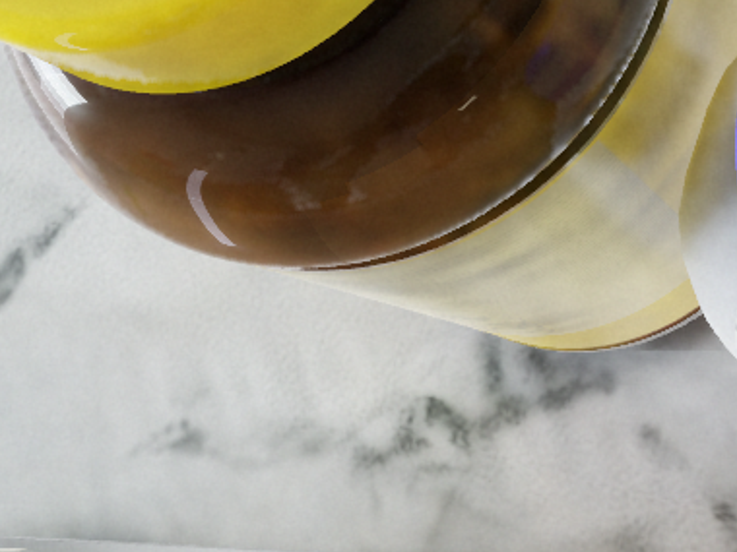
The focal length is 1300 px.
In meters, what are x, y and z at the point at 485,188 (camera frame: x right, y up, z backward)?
(0.012, 0.009, -0.129)

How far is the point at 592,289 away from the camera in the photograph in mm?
184

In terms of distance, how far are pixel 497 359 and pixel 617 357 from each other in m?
0.024

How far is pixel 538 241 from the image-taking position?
15.1cm

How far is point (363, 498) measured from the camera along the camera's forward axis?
0.264m

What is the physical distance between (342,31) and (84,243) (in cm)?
19.1

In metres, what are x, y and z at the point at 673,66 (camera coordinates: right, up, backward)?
(0.034, 0.023, -0.142)

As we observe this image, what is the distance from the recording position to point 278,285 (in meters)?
0.279

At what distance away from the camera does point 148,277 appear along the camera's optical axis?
292 millimetres

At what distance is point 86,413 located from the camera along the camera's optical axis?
294 mm

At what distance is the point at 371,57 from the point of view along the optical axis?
122 millimetres

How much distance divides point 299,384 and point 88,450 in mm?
53

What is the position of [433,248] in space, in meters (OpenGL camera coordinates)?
(0.007, 0.003, -0.140)

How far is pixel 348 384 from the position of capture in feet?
0.883

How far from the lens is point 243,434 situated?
277 mm
